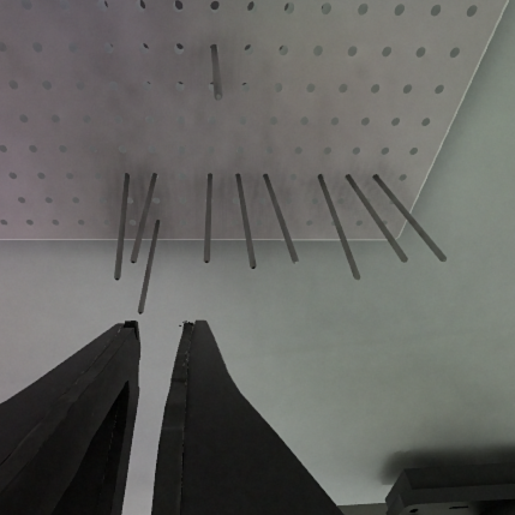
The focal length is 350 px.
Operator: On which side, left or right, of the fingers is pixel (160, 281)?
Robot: Left, judging by the image.
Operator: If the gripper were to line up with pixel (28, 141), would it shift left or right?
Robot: From what I can see, left.
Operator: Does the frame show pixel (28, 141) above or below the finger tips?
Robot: In the frame, pixel (28, 141) is above the finger tips.
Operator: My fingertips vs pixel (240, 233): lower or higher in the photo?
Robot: The fingertips are lower in the photo.
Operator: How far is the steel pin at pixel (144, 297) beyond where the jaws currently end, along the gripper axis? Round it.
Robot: Approx. 2 cm.
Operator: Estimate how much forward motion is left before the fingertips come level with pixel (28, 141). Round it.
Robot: Roughly 5 cm.
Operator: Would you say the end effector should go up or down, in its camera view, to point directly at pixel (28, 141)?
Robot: Needs to go up.
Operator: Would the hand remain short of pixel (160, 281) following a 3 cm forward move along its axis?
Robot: Yes
